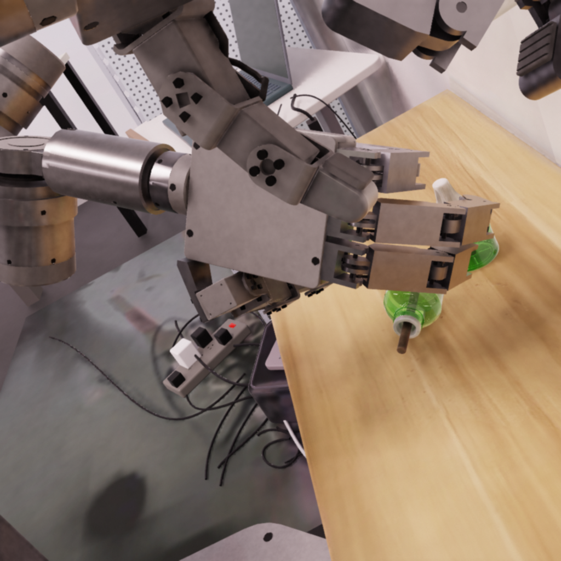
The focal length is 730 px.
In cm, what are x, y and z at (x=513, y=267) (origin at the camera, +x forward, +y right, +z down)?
(59.3, 18.8, -1.1)

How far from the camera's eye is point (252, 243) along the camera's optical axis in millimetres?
476

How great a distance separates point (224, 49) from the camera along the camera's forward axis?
291 millimetres

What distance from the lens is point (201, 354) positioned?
2.05m

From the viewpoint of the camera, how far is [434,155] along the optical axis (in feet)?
2.67

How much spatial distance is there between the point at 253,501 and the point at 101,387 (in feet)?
2.86

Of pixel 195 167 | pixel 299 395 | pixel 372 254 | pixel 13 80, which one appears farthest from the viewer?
pixel 13 80

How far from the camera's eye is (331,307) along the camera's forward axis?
0.68 m

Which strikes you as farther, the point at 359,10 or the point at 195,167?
the point at 195,167

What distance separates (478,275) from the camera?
23.88 inches

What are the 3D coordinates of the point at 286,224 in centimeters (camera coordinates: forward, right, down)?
(46.2, 0.4, -3.5)

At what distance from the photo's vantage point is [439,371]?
0.54 meters

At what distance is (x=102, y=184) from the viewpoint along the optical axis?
1.684ft

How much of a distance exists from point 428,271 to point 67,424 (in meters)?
1.91

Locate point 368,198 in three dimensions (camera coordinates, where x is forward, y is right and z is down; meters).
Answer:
(0.276, 0.033, -0.031)

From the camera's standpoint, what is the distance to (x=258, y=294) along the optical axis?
0.50m

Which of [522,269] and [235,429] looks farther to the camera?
[235,429]

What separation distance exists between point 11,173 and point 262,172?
1.098ft

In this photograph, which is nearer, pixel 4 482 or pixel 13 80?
pixel 13 80

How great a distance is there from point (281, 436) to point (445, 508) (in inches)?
48.76

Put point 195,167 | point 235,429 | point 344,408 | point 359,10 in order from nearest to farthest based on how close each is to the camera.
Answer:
point 359,10 → point 195,167 → point 344,408 → point 235,429

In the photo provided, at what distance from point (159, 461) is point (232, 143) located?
1632 mm

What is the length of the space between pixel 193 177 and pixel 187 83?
0.715 feet
